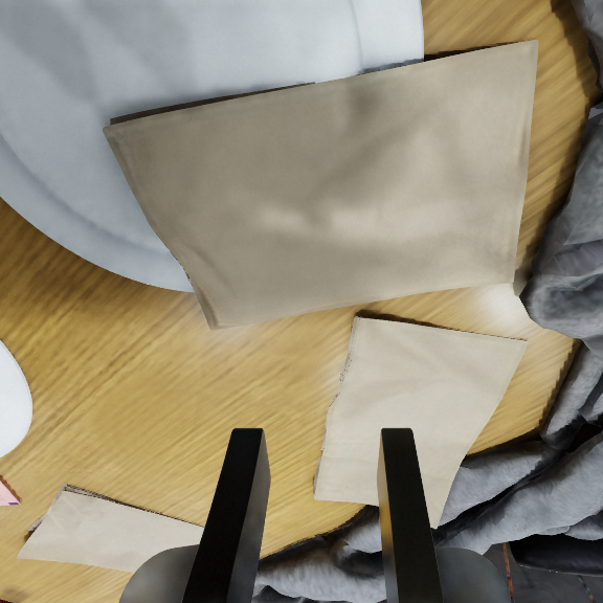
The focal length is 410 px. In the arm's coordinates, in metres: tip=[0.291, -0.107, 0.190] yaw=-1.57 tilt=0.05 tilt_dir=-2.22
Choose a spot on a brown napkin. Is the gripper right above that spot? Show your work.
Brown napkin: at (354, 194)
Spot straight below the gripper: (323, 254)
Error right in the image ≈ 0.014 m
Error up in the image ≈ 0.030 m
Image right, in the arm's axes = (cos(yaw), sin(yaw)) = (cos(-1.57), sin(-1.57)) = (0.001, -1.000)
Image up, in the arm's axes = (-sin(yaw), cos(yaw)) = (1.000, 0.001)
Move = error right × image right + error up × image up = 0.014 × (0.001, -1.000) + 0.030 × (1.000, 0.001) = (0.030, -0.014) m
New position = tip + move = (0.291, -0.107) + (0.030, -0.014) = (0.321, -0.121) m
Distance to move = √(0.030² + (-0.014)²) = 0.033 m
Lined up (within 0.02 m)? 0.033 ≥ 0.02, so no
